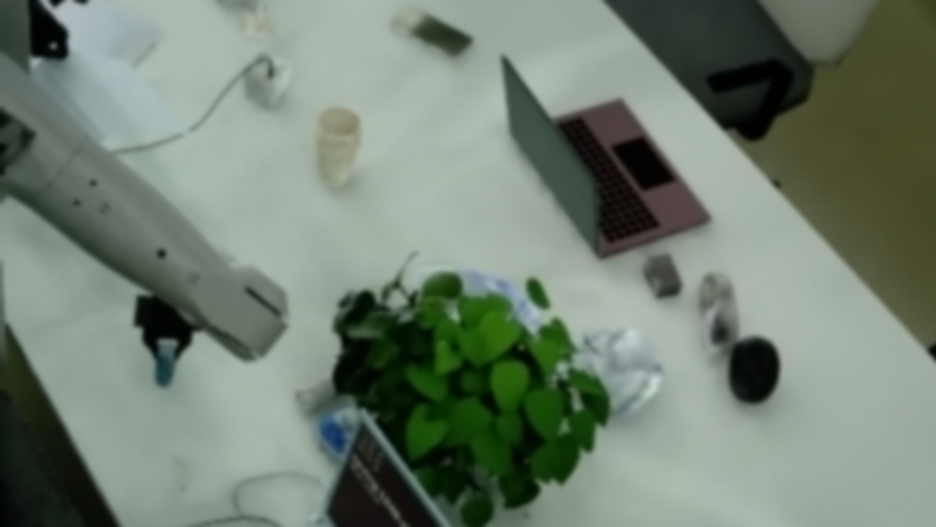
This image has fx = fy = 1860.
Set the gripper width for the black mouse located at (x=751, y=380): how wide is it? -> 0.09 m
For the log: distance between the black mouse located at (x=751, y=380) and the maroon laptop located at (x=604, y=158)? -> 0.56 m
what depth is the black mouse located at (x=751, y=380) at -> 3.04 m
